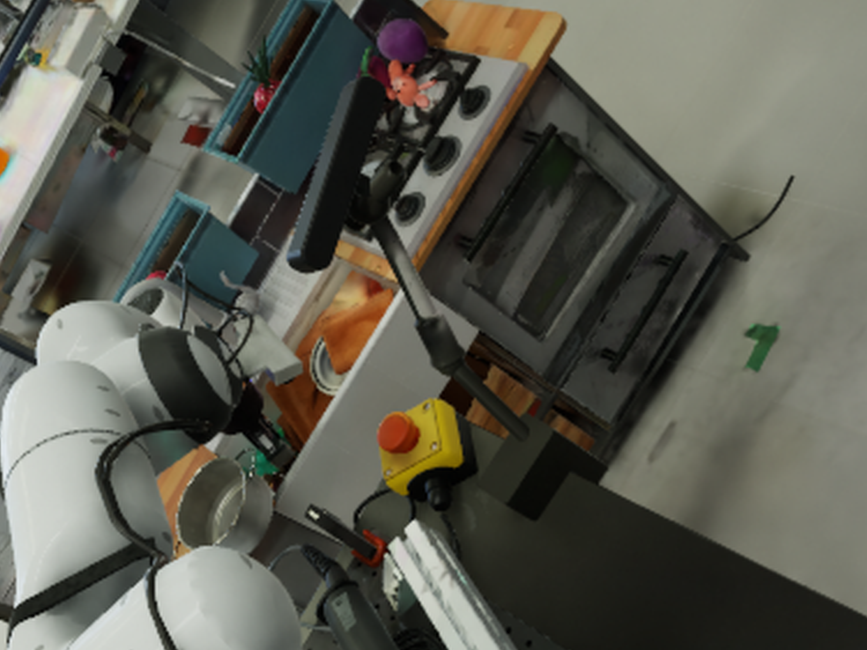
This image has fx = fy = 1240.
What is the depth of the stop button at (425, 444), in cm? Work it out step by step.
Actual size ≈ 10.6 cm
Endpoints: (417, 404), (438, 510)
Size in pixels = √((438 - 417)² + (510 - 404)²) = 108 px
Depth = focal length · actual size / size in pixels = 1240 · 10.6 / 108 = 121.7 cm
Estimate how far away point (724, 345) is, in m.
1.89
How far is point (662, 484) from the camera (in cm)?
187.1
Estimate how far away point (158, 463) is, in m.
1.02
